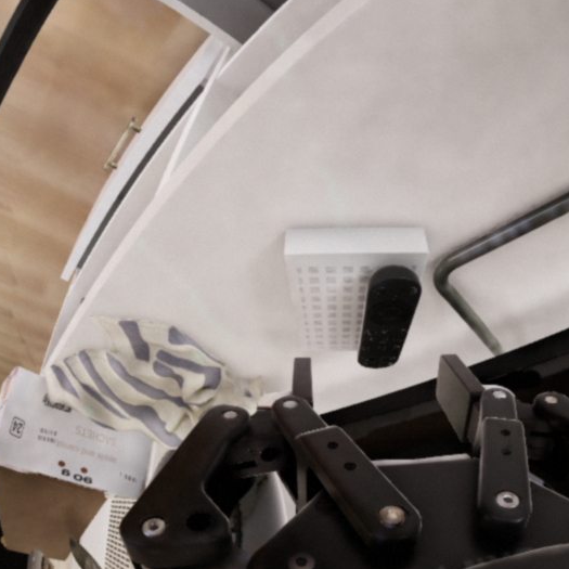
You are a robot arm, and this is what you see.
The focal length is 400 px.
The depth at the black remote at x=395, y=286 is 227 mm.
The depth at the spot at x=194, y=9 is 353 mm.
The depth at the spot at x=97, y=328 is 367 mm.
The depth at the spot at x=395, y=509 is 66 mm.
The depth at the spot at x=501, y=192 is 205 mm.
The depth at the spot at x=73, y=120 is 800 mm.
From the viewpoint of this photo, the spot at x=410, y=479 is 84 mm away.
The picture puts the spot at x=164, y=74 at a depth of 721 mm.
